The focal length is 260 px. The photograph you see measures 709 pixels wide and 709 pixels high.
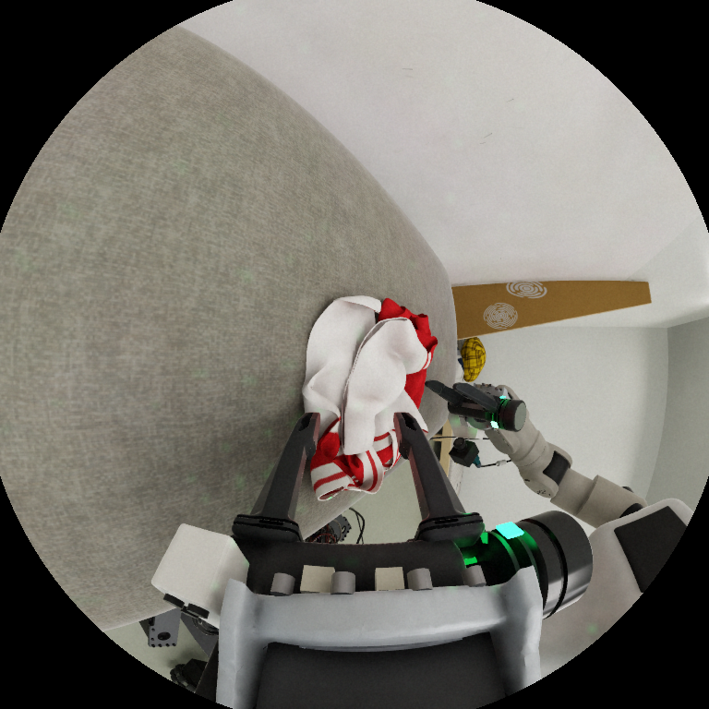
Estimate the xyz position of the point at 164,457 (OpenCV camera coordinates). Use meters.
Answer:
(-0.084, 0.045, 0.086)

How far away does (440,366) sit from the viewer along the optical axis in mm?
476

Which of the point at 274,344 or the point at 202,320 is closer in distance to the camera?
the point at 202,320

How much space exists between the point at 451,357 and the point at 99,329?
598 mm

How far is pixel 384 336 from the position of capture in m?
0.214

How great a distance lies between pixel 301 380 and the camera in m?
0.162

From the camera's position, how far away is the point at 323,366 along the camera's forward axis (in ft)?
0.531

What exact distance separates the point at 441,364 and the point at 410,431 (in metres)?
0.392

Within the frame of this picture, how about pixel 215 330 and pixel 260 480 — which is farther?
pixel 260 480

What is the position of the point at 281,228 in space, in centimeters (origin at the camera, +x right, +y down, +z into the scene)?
(-4.5, -7.7, 14.1)

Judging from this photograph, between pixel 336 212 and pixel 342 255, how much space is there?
0.128 ft

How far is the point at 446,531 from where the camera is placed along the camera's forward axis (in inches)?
2.47

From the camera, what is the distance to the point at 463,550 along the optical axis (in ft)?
0.214

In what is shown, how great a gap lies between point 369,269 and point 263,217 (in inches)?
5.01

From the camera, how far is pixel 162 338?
8.7cm

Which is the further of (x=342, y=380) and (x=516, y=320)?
(x=516, y=320)

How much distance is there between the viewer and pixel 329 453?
0.164m

